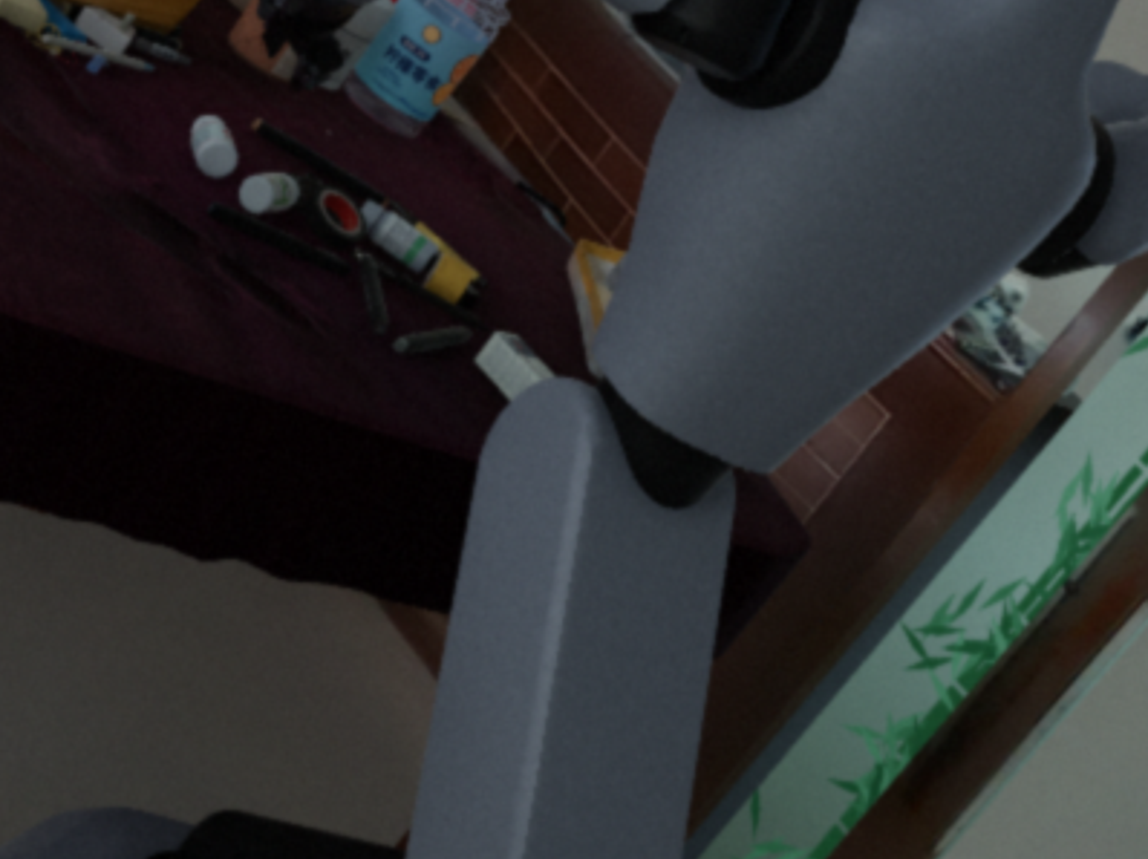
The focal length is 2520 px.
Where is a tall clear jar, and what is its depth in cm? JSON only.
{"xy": [465, 24], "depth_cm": 265.0}
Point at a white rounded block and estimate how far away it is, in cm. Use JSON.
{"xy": [18, 12], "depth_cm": 220.6}
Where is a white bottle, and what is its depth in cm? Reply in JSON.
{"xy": [408, 243], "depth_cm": 234.5}
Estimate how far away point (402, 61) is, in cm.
266.5
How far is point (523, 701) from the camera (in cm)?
185.4
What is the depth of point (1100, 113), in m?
2.286
